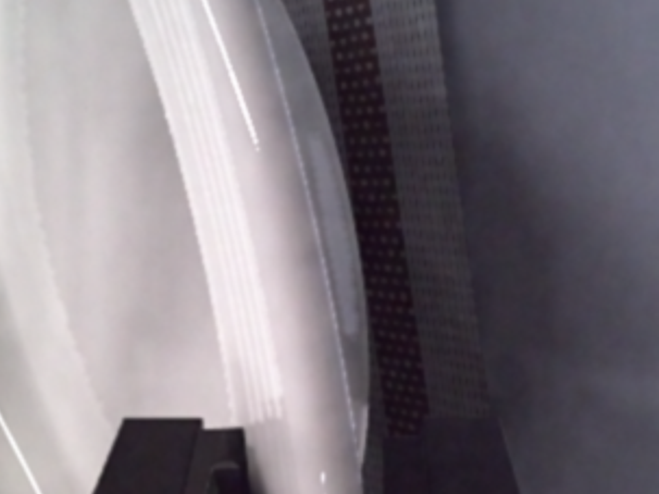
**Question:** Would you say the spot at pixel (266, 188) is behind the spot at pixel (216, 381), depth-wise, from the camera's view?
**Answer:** No.

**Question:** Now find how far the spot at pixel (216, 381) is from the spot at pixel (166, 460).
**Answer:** 5.7 centimeters.

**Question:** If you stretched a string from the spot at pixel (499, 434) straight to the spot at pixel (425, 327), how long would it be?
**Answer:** 6.8 centimeters.

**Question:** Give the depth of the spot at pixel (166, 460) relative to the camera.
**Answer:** 9.5 centimeters.

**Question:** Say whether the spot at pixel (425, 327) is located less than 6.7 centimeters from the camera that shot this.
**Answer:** No.

